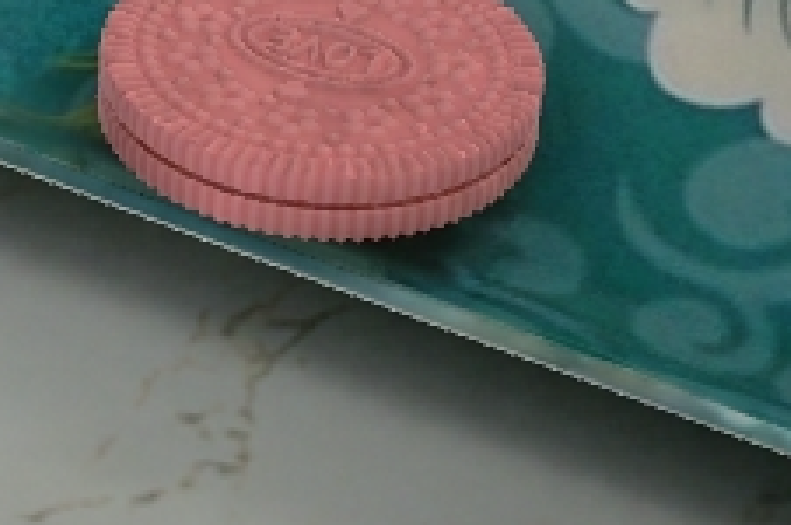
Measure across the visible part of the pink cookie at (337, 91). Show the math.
Real size ≈ 4.3 cm
Endpoints: (98, 73), (538, 107)
Size in pixels = √((538 - 98)² + (107 - 73)²) = 441 px
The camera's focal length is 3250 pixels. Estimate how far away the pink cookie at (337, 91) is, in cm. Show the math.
Distance from the camera = focal length · real size / size in pixels = 3250 · 4.3 / 441 = 31.7 cm
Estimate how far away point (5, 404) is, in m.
0.32
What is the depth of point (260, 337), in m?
0.33
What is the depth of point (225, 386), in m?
0.32
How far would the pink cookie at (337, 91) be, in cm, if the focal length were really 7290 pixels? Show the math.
Distance from the camera = focal length · real size / size in pixels = 7290 · 4.3 / 441 = 71.1 cm
